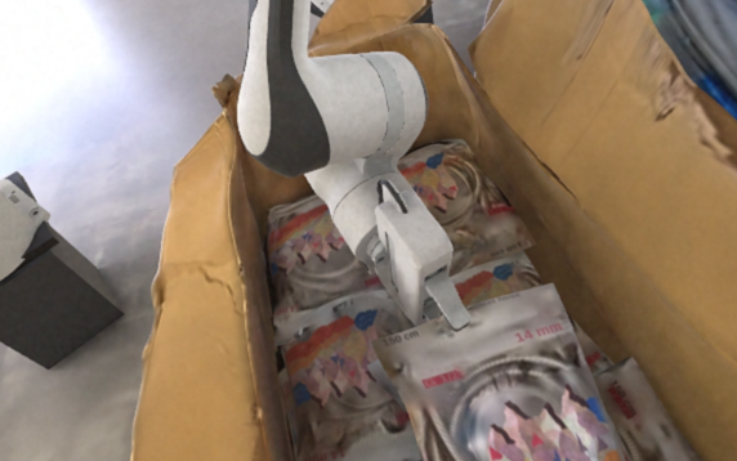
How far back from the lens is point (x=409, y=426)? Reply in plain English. 58.4 cm or so.
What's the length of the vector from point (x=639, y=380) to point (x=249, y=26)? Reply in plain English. roughly 52.4 cm
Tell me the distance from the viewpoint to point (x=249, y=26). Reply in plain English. I'd estimate 43.1 cm.
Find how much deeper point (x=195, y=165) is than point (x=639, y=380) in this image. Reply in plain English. My estimate is 10.4 cm.
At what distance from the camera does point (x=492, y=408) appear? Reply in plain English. Roughly 45.4 cm.
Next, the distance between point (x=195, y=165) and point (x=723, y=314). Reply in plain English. They're about 57.3 cm apart.
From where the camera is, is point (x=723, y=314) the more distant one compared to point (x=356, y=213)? no
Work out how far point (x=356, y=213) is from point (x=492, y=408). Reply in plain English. Just about 21.6 cm.
